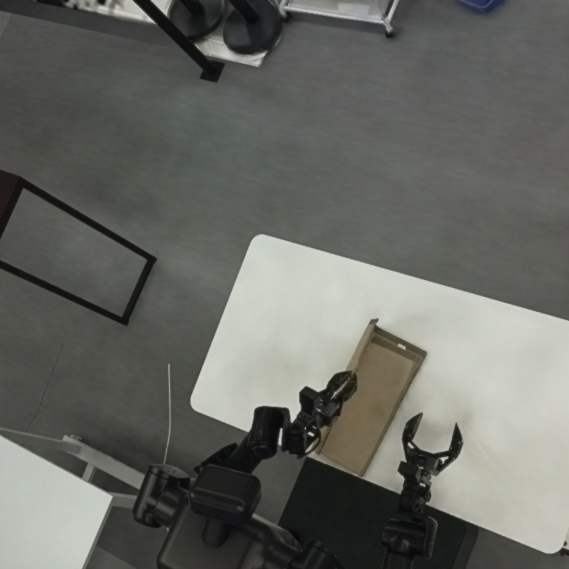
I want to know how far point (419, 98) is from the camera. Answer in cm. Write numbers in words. three hundred seventy-nine centimetres
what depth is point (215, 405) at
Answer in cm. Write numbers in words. two hundred eighty-eight centimetres
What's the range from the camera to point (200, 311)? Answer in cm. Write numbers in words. three hundred ninety-three centimetres
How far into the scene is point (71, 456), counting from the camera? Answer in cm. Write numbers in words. four hundred centimetres
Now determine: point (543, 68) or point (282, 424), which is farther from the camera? point (543, 68)
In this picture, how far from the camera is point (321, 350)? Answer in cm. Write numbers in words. two hundred seventy-nine centimetres
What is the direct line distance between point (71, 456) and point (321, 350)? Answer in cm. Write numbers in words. one hundred sixty-eight centimetres
